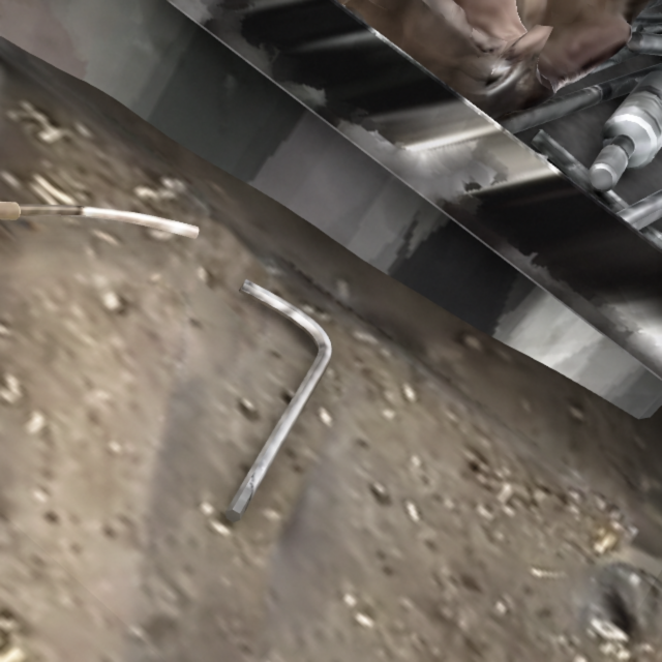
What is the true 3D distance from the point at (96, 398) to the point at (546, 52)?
Close to 0.221 m.
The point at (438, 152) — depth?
That's 0.503 m.
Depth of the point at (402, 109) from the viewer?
I'd say 0.499 m.
